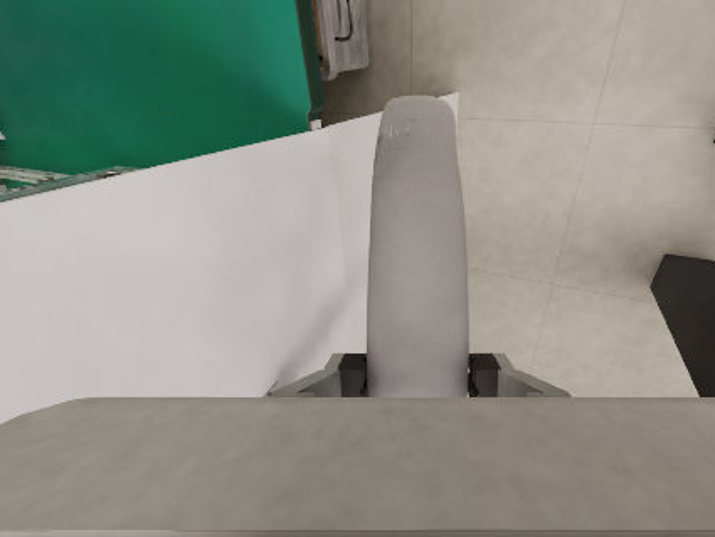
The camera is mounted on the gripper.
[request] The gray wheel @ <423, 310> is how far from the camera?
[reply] I'd say 12.1 centimetres.
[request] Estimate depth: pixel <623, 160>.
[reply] Somewhere near 85.8 centimetres.
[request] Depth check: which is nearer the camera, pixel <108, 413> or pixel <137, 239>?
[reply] Pretty sure it's pixel <108, 413>.
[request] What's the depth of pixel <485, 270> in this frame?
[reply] Maybe 129.1 centimetres.
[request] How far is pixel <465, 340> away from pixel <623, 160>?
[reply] ~114.8 centimetres
